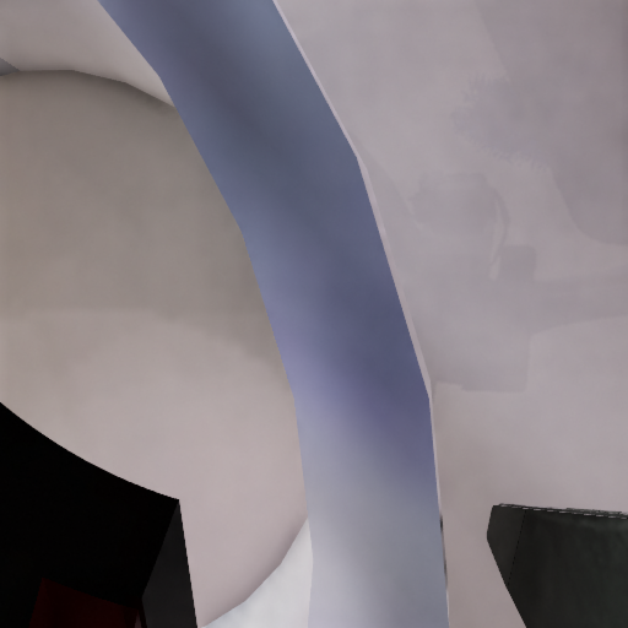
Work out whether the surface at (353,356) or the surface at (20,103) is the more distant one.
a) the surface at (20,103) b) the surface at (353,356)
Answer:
a)
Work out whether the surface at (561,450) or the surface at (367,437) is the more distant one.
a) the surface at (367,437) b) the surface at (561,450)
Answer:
b)
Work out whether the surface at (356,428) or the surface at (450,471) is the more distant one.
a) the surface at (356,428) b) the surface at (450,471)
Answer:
b)
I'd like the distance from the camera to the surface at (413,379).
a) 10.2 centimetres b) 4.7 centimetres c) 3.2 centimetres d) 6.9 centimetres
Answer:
d)
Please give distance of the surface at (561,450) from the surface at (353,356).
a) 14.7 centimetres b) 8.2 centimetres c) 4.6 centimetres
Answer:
a)
